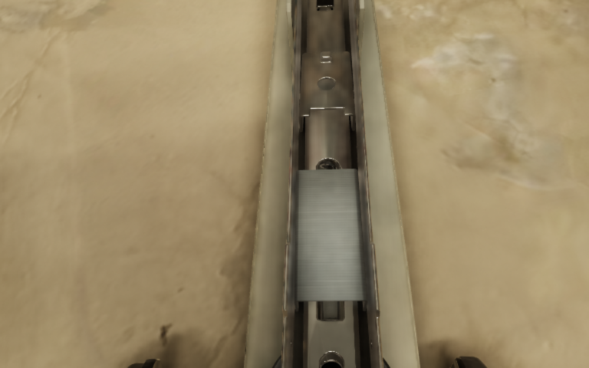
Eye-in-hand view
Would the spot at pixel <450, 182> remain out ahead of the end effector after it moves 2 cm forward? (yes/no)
yes
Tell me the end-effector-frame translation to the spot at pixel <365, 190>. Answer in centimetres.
1.2 cm to the right, 3.9 cm up, 1.3 cm forward
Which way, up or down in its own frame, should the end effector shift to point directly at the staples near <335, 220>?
up
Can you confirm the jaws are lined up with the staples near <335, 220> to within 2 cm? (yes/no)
no
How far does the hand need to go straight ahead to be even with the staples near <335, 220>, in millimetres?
12 mm
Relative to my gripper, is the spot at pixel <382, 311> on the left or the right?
right
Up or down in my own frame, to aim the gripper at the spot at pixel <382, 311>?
up
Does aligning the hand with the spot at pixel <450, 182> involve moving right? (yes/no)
yes
